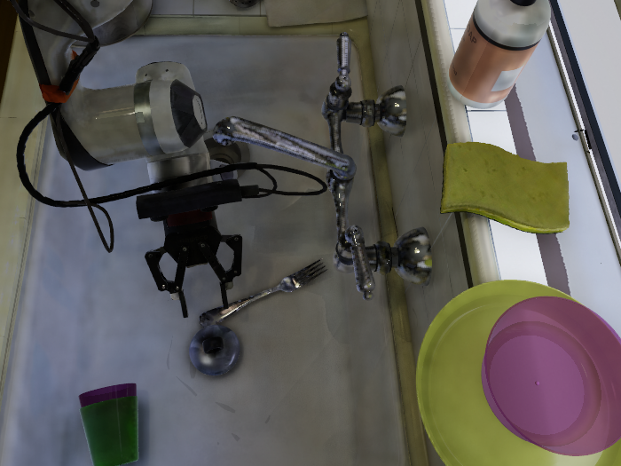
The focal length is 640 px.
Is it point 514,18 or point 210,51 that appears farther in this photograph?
point 210,51

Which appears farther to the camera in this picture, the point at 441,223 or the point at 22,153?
the point at 22,153

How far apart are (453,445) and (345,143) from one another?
0.625 meters

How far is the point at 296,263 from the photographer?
1.046 m

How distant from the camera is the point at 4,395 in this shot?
793mm

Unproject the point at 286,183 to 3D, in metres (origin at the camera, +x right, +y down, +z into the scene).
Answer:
(-0.042, -0.087, 1.108)

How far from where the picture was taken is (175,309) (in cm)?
100.8

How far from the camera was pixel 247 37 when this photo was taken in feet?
3.393

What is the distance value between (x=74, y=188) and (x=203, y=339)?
306 mm

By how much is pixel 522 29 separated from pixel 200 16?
0.628 meters

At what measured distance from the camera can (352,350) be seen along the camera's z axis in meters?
0.953

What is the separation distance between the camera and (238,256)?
922 millimetres

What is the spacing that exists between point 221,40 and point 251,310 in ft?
1.445

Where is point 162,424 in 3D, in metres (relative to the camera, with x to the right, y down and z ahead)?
(-0.211, 0.273, 0.936)

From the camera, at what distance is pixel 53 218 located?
91.3 cm

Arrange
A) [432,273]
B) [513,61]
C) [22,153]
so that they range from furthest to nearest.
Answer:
[22,153], [432,273], [513,61]

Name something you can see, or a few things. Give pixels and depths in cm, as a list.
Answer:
- pink bowl (542, 357): 54.4 cm
- faucet spout (307, 149): 72.0 cm
- soap bottle (480, 48): 57.3 cm
- yellow green sponge (498, 172): 59.3 cm

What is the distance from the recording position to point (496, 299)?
0.560 metres
